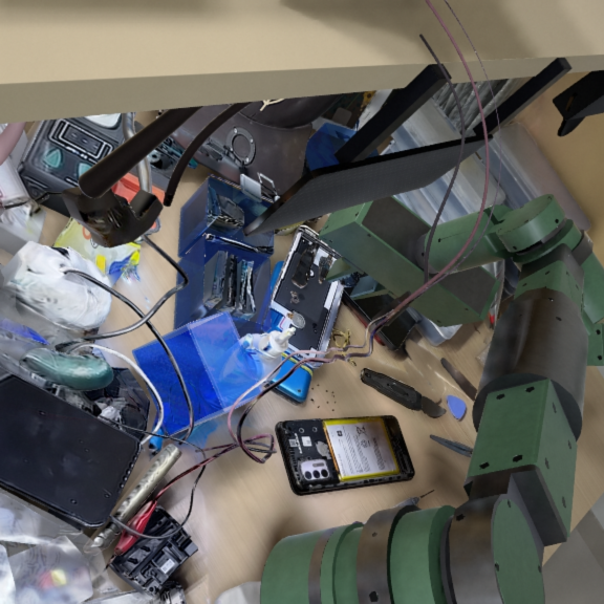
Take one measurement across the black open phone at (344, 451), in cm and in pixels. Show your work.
Physical size ≈ 7.4 cm
Edges: (340, 418), (350, 489)
Apparent size = √((350 − 340)² + (489 − 418)²) = 72 px
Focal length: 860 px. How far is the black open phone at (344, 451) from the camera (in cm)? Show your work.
Distance from the camera = focal length × physical size / apparent size = 860 × 7.4 / 72 = 88.4 cm
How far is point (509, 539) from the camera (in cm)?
36.1
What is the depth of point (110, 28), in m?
0.28
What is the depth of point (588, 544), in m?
2.38
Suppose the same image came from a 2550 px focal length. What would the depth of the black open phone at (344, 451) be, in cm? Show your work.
Distance from the camera = focal length × physical size / apparent size = 2550 × 7.4 / 72 = 262.1 cm
